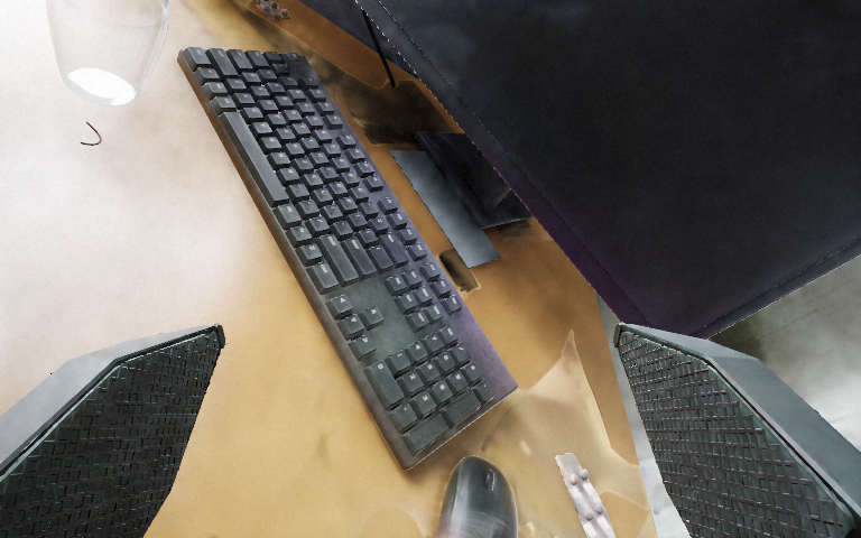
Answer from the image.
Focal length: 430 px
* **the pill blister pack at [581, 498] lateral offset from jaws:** right 5.5 in
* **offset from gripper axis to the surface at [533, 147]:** right 3.9 in, then down 0.7 in
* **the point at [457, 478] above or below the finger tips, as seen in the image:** below
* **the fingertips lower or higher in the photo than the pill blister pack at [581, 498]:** higher
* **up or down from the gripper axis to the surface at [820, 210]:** down
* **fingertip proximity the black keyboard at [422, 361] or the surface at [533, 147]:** the black keyboard
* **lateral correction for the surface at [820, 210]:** right 11.4 in
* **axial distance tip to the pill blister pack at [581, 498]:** 7.4 in
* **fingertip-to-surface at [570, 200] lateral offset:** right 5.2 in
